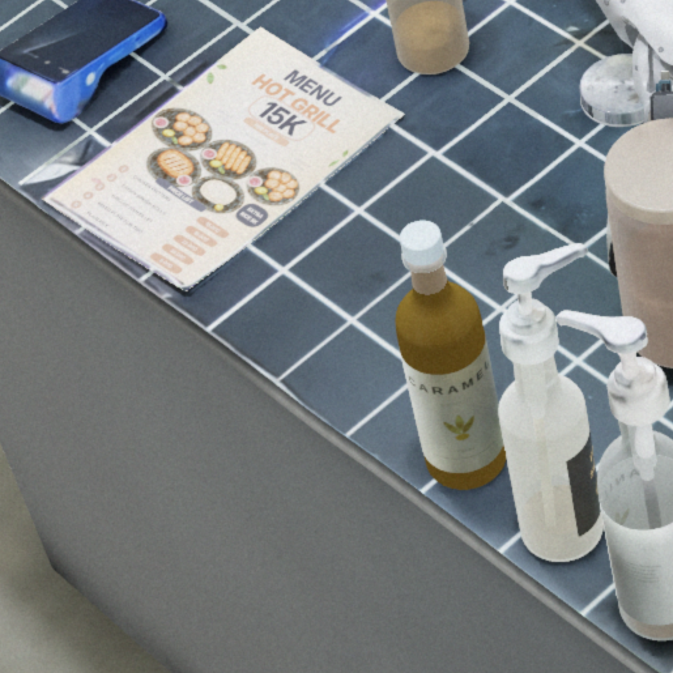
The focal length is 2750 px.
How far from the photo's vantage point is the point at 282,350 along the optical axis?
255.8 centimetres

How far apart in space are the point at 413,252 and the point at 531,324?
126mm

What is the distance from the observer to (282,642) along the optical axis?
10.108 feet

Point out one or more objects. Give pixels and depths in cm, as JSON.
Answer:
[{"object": "clear syrup bottle", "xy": [660, 556], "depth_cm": 218.5}, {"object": "blue handheld card terminal", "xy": [79, 42], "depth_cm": 282.1}, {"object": "amber syrup bottle", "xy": [463, 356], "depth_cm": 228.4}, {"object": "paper menu sheet", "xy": [289, 122], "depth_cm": 275.2}]

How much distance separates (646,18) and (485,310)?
303 millimetres

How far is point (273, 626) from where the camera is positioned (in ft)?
10.074

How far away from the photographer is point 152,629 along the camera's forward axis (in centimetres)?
349.9

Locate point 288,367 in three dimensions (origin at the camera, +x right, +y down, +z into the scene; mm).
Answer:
(-45, 29, 2543)

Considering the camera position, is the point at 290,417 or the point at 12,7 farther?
the point at 12,7

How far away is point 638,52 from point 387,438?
42.5 cm

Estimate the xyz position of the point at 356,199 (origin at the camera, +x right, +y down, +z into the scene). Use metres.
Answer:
(0.019, -0.133, 2.669)

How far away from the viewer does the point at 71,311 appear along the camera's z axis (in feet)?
9.595

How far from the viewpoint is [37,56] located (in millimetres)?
2802

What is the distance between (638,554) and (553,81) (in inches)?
27.18

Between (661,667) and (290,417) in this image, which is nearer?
(661,667)

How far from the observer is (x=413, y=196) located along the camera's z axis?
2659mm

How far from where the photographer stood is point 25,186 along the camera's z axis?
2.757 meters

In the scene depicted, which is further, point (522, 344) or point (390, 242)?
point (390, 242)
